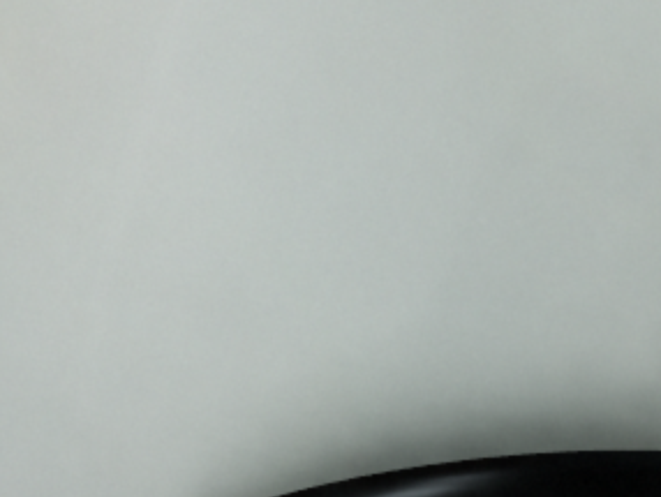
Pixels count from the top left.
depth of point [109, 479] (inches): 5.3
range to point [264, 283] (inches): 4.9
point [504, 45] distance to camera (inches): 4.4
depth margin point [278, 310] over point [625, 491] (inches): 1.4
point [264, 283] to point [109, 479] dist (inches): 2.3
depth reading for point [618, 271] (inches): 4.5
